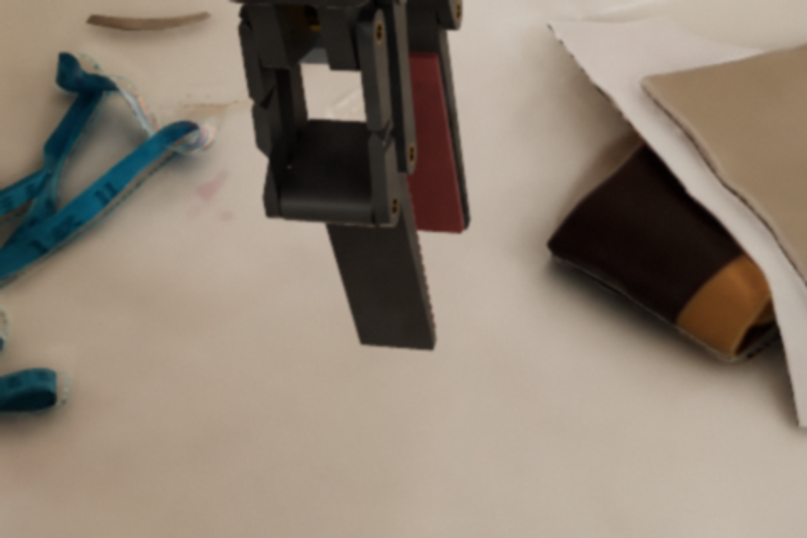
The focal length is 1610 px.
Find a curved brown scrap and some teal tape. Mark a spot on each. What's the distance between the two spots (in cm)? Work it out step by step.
Curved brown scrap: pixel (147, 26), depth: about 67.9 cm
Teal tape: pixel (39, 227), depth: about 60.5 cm
Difference across the image: about 9.6 cm
Depth difference = 67.9 - 60.5 = 7.4 cm
Total distance = sqrt(difference across the image^2 + depth difference^2) = sqrt(9.6^2 + 7.4^2) = 12.1 cm
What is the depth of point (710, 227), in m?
0.602
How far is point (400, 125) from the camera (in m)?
0.406
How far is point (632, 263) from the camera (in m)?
0.592
